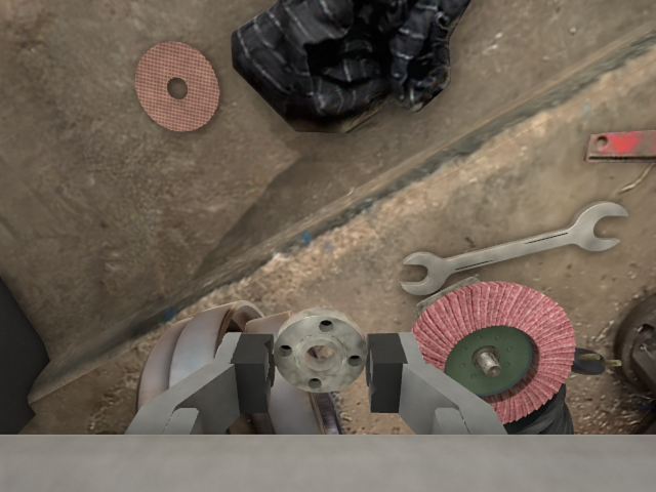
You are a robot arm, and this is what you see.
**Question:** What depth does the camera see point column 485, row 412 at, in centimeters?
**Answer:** It's 8.2 cm away.

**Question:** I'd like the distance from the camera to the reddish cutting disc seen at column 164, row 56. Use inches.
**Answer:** It's about 10.8 in away.

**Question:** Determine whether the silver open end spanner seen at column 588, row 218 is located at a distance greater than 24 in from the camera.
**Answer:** no

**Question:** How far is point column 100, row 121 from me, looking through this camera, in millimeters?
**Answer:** Around 291 mm.

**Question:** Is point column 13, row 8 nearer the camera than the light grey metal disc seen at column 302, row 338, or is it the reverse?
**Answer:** The light grey metal disc seen at column 302, row 338 is the nearer one.

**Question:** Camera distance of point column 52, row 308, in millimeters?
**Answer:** The camera is 344 mm from point column 52, row 308.

